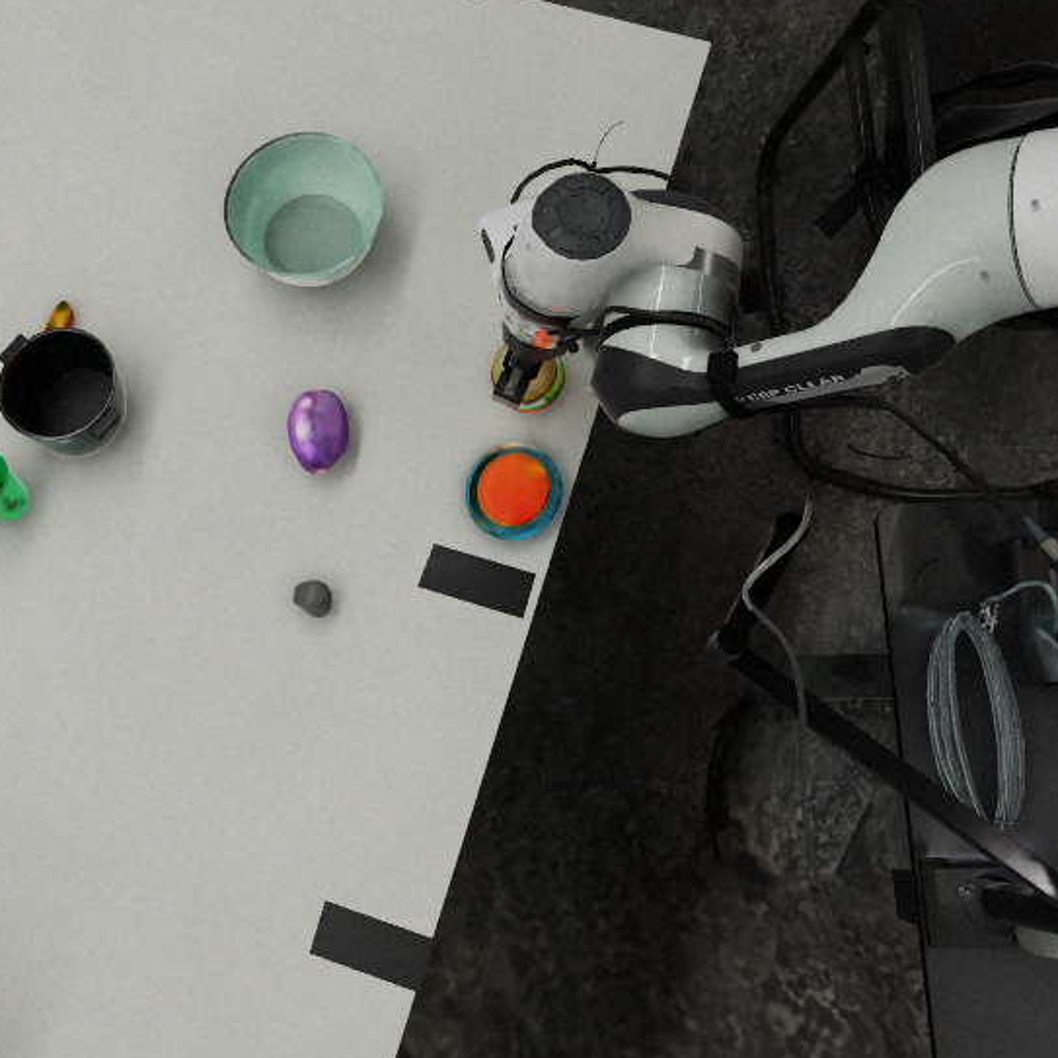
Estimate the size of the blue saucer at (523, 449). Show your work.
Physical size ≈ 9.8 cm
Edge pixels: (514, 442), (514, 539)
Size in pixels = 539 - 442 = 97 px
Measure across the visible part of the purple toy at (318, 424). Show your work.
Physical size ≈ 8.2 cm
Edge pixels: (318, 390), (318, 472)
Size in pixels = 472 - 390 = 82 px
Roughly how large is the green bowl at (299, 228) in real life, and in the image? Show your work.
Physical size ≈ 16.4 cm
Edge pixels: (269, 274), (338, 136)
Size in pixels = √((338 - 269)² + (274 - 136)²) = 154 px
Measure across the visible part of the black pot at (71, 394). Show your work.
Physical size ≈ 12.8 cm
Edge pixels: (61, 327), (61, 455)
Size in pixels = 455 - 327 = 128 px
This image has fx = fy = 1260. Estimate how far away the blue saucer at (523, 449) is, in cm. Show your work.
Distance = focal length · physical size / size in pixels = 1260 · 9.8 / 97 = 127.3 cm
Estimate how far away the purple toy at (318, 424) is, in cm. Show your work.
Distance = focal length · physical size / size in pixels = 1260 · 8.2 / 82 = 126.0 cm
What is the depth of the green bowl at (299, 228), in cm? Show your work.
Distance = focal length · physical size / size in pixels = 1260 · 16.4 / 154 = 134.2 cm
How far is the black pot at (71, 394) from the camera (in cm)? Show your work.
Distance = focal length · physical size / size in pixels = 1260 · 12.8 / 128 = 126.0 cm
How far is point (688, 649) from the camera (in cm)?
199.0
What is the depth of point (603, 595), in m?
2.021
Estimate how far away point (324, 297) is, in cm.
133.0
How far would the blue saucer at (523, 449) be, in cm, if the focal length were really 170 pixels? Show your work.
Distance = focal length · physical size / size in pixels = 170 · 9.8 / 97 = 17.2 cm
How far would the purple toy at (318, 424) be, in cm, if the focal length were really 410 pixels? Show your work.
Distance = focal length · physical size / size in pixels = 410 · 8.2 / 82 = 41.0 cm
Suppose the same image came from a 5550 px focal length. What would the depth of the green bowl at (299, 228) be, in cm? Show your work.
Distance = focal length · physical size / size in pixels = 5550 · 16.4 / 154 = 591.0 cm
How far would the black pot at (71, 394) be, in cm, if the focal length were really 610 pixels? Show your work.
Distance = focal length · physical size / size in pixels = 610 · 12.8 / 128 = 61.0 cm
